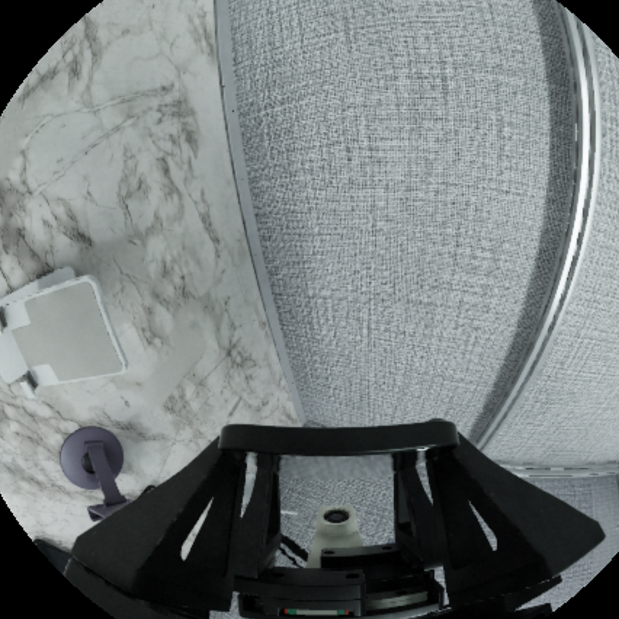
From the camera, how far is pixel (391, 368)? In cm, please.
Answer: Roughly 48.8 cm.
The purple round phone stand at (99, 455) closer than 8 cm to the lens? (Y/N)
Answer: N
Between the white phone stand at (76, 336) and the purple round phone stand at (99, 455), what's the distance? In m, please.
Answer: About 0.171 m, straight-line.
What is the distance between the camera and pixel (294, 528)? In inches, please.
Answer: About 19.4 in from the camera.
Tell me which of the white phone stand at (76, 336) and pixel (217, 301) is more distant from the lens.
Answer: Pixel (217, 301) is farther.
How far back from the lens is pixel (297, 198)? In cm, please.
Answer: That's 37.7 cm.
